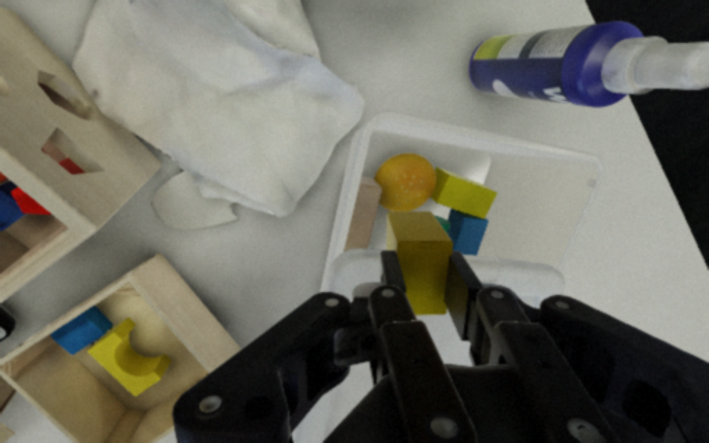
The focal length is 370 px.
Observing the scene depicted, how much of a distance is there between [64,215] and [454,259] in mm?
190

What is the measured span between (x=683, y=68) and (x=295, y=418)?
234 mm

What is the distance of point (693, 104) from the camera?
1.347m

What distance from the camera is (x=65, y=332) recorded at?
33.2 cm

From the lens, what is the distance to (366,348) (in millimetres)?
119

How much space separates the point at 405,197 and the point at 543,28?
0.673 ft

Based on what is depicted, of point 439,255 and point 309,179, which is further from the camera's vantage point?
point 309,179

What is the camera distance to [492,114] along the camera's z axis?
37.2 cm

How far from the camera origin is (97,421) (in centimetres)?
33.8

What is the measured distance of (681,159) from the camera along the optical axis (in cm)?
143.3

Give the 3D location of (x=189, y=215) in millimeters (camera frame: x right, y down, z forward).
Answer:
(-151, -6, 341)

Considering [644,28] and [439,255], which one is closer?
[439,255]

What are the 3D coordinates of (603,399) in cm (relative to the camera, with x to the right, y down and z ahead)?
(7.3, 5.2, 10.9)

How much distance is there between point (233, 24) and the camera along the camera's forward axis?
22.1 cm

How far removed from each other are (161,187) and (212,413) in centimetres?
29.5

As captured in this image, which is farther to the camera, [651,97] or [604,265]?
[651,97]

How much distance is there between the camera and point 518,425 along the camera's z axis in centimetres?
7.6

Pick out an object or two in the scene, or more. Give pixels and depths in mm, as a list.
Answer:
- clear container [550,182]: 328 mm
- yellow block [114,352]: 329 mm
- white crumpled tissue paper [261,94]: 278 mm
- round orange toy [399,190]: 353 mm
- blue spray bottle [526,60]: 270 mm
- flat off-white scrap [182,205]: 336 mm
